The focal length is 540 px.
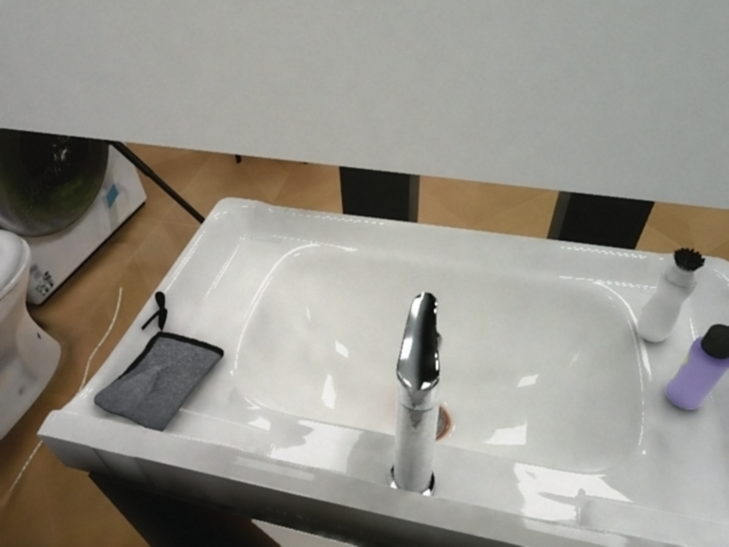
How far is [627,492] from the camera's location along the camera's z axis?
595 mm

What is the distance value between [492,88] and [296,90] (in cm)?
7.4

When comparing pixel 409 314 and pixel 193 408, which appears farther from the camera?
pixel 193 408

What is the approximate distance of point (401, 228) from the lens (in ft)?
2.855

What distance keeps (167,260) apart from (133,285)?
152 millimetres

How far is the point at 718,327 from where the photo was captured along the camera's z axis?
23.34 inches

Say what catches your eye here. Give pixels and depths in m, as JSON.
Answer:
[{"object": "shampoo bottle", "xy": [695, 391], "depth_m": 0.630}, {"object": "grey cloth", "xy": [153, 400], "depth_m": 0.637}, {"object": "white bottle", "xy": [674, 279], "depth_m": 0.652}, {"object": "tap lever", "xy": [424, 362], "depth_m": 0.484}]

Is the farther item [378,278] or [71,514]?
[71,514]

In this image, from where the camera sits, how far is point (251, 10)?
0.631 feet

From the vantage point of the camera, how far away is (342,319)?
2.903ft

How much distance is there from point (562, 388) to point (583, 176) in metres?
0.646

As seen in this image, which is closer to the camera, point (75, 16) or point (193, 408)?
point (75, 16)

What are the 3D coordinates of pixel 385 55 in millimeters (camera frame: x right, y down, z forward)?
(8, -77, 192)

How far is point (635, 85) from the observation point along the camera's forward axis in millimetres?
179

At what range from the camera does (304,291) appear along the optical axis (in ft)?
2.884

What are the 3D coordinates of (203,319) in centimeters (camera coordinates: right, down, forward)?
(-23.3, 6.7, 78.6)

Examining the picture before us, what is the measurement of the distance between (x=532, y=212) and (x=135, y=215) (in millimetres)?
1591

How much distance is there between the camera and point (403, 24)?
0.183m
